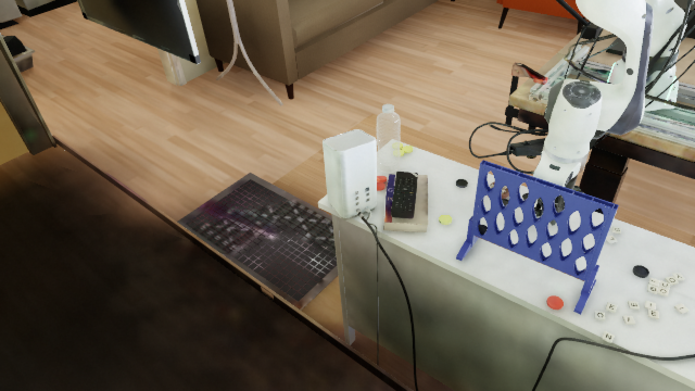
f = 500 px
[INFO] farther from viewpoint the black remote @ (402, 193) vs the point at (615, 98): the black remote @ (402, 193)
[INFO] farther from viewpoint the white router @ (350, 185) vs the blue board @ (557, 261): the white router
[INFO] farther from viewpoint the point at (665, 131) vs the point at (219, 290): the point at (219, 290)
